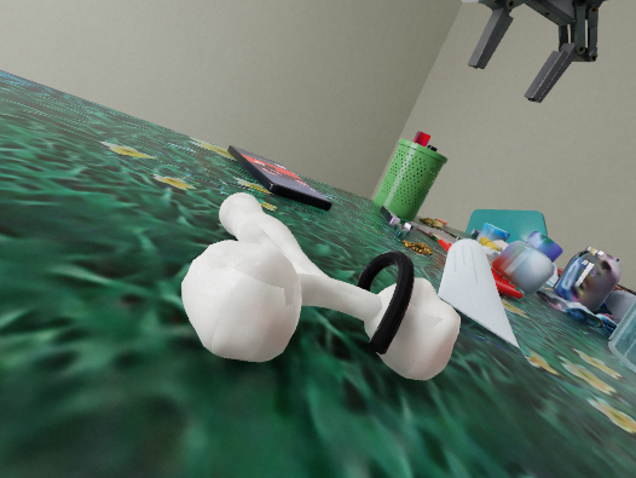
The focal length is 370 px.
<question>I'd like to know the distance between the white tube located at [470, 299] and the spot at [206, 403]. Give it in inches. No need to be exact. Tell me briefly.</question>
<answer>Around 7 inches.</answer>
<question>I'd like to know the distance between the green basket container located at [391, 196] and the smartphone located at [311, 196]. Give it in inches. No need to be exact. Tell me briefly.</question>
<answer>Around 10 inches.</answer>
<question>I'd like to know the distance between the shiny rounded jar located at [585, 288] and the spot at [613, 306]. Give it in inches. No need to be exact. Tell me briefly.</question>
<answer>Around 3 inches.</answer>
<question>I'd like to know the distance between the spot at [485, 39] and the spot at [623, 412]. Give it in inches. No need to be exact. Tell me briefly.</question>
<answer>Around 16 inches.</answer>
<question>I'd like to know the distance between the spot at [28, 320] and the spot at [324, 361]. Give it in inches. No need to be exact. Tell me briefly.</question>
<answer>Around 3 inches.</answer>
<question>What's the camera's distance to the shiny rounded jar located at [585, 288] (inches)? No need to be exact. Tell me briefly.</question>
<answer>Close to 19 inches.</answer>
